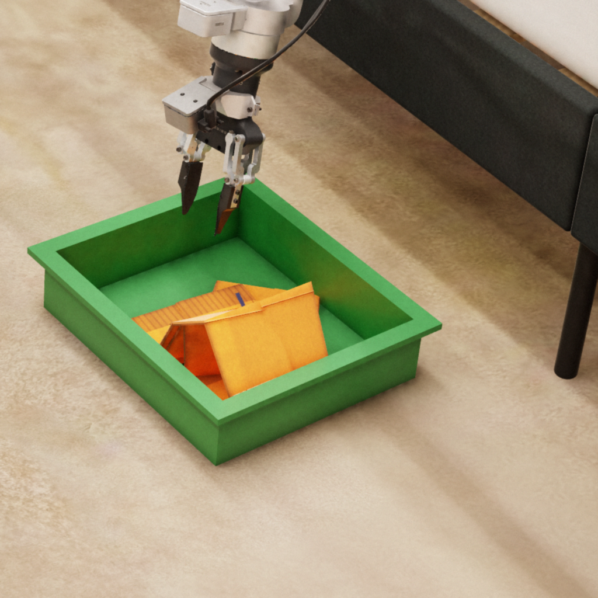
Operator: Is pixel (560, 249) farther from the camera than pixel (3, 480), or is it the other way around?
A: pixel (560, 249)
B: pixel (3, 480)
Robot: A
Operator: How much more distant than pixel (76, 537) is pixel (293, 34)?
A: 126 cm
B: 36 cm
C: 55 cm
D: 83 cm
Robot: D
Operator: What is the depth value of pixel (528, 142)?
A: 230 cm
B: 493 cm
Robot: A
